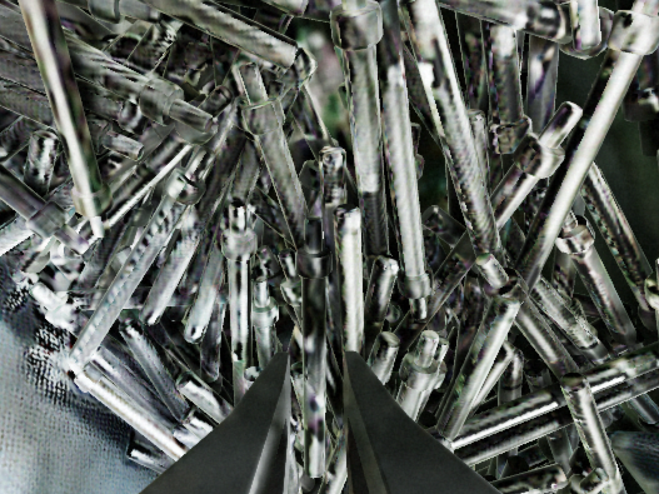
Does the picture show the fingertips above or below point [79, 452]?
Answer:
above
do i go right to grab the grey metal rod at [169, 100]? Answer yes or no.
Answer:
no
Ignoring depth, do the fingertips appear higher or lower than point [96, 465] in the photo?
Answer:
higher
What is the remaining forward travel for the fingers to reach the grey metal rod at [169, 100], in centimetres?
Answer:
1.1 cm
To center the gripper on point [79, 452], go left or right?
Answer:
left
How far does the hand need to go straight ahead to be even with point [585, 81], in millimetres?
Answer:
31 mm
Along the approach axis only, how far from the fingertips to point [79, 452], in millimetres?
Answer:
6 mm
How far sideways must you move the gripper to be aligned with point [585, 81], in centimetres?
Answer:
right by 6.3 cm
